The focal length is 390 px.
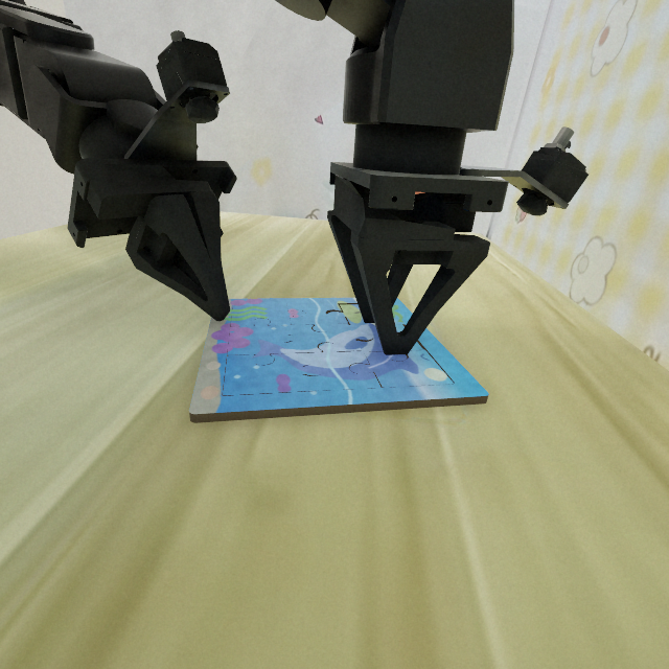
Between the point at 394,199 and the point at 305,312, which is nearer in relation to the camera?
the point at 394,199

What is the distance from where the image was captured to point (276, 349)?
23.1 cm

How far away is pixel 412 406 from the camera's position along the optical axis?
19.3 cm

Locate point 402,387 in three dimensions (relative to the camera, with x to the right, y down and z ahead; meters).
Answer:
(0.035, 0.027, 0.202)

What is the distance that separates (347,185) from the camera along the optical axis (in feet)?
0.686

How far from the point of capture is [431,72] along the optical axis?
16.1 centimetres

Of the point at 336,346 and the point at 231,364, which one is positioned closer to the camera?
the point at 231,364

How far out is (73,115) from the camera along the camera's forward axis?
9.58 inches

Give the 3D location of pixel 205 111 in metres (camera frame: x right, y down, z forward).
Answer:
(-0.068, -0.118, 0.208)

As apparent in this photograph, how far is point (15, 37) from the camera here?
275 millimetres

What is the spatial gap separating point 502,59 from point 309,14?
0.089 meters

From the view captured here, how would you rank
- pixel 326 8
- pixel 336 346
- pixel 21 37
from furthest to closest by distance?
pixel 21 37, pixel 336 346, pixel 326 8

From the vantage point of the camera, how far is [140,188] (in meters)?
0.230

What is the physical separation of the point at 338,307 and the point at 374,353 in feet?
0.246

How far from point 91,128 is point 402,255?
21.9 centimetres

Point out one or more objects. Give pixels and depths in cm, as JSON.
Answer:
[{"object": "blue dolphin puzzle board", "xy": [206, 410], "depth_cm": 17.5}]

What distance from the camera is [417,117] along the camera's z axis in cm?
16.7

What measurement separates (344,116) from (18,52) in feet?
0.857
